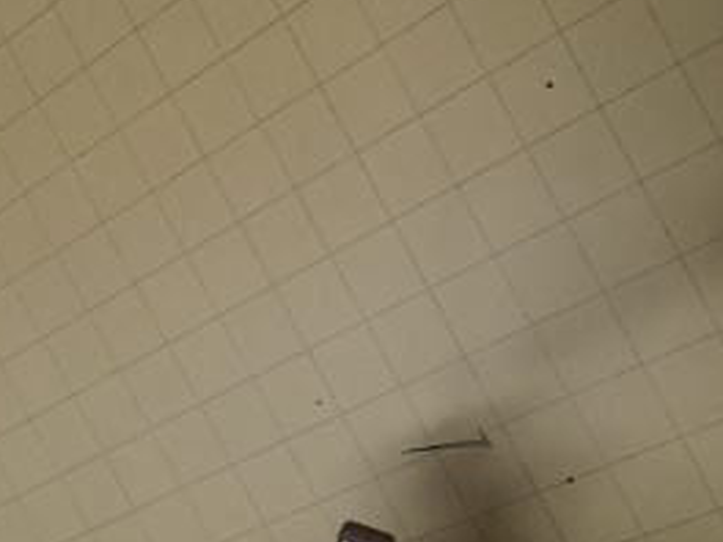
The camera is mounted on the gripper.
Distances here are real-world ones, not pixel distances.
A straight line from the spot at pixel (509,425) to the spot at pixel (37,323) would be 189 mm long.
Of the spot at pixel (713,42) and the spot at pixel (37,323), the more remote from the camera is the spot at pixel (37,323).
Looking at the spot at pixel (1,485) and the spot at pixel (262,81), the one further back is the spot at pixel (1,485).
